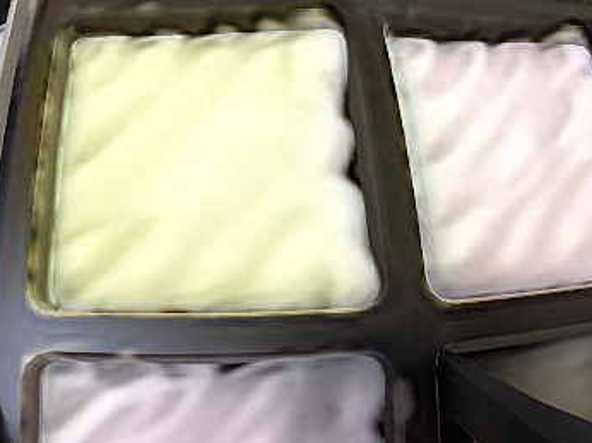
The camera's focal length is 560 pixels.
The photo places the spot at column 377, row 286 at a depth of 11.5 cm.
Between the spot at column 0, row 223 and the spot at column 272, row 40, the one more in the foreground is the spot at column 0, row 223.
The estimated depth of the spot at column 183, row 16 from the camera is 12.4 cm.
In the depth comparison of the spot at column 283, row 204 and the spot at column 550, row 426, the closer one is the spot at column 550, row 426.
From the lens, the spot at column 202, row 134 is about 12.0 cm away.
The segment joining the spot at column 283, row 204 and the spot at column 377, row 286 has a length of 2.6 cm.
